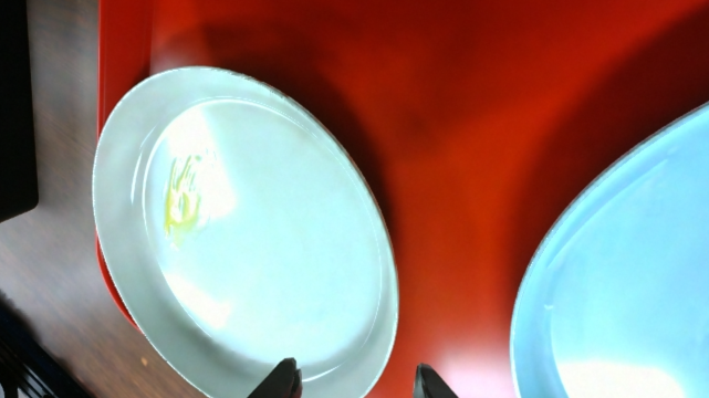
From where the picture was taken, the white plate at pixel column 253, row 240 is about 0.177m away.
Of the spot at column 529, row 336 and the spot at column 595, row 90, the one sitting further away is the spot at column 529, row 336.
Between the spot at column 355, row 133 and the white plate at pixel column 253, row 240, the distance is 0.081m.
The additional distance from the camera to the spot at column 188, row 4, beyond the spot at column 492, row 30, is 0.044m.
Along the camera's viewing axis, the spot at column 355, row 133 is 0.142m out.
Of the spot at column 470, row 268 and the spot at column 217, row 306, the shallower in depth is the spot at column 470, row 268.
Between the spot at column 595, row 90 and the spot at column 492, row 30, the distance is 0.038m.
